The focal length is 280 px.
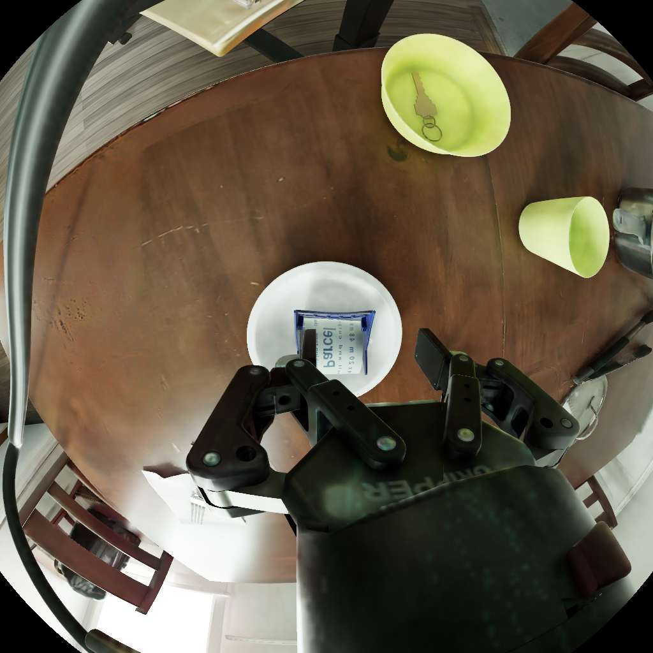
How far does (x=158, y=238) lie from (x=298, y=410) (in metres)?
0.222

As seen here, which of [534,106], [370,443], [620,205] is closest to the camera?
[370,443]

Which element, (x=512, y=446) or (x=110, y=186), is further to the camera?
(x=110, y=186)

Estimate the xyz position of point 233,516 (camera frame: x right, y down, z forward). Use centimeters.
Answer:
(-3.1, 6.2, 7.4)

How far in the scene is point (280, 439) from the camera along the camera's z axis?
32.7 centimetres

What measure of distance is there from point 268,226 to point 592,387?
1.916 ft

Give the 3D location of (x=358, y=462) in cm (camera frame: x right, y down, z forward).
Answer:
(0.9, 3.9, 7.3)

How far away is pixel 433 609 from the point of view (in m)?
0.021

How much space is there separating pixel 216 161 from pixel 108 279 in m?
0.173

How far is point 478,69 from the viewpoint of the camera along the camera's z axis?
0.150 meters

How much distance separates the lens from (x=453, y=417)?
0.080 meters

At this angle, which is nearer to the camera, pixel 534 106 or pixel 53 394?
pixel 534 106

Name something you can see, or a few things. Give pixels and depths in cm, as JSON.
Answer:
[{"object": "key", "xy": [421, 105], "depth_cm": 19.2}, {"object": "kitchen utensils", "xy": [595, 367], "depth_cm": 30.8}, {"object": "chair", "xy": [70, 507], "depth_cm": 37.2}, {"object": "yellow-green bowl", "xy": [471, 106], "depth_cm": 19.0}, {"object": "light green cup", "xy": [545, 227], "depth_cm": 19.3}]

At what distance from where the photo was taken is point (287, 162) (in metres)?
0.215

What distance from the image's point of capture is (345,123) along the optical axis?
203 mm

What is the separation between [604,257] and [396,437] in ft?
0.941

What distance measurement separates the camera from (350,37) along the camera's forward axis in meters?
0.333

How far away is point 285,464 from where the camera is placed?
0.346 metres
